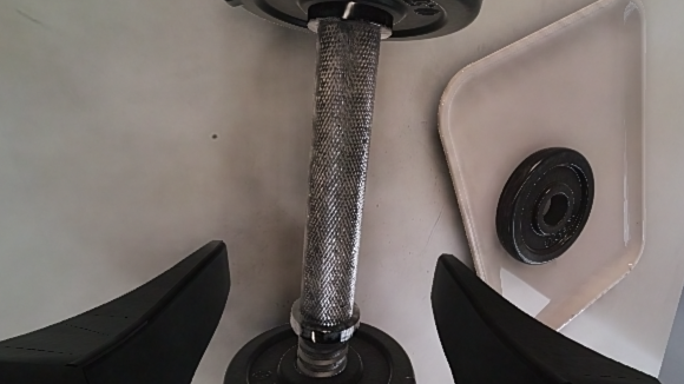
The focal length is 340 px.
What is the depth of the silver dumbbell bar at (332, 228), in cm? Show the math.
Actual size ≈ 15.5 cm
Opposite edges: (320, 377), (351, 2)
Size in pixels = √((351 - 320)² + (377 - 2)²) = 376 px
Distance = focal length × actual size / size in pixels = 340 × 15.5 / 376 = 14.0 cm
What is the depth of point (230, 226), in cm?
18.0
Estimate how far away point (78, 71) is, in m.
0.139
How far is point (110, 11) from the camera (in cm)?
13.8
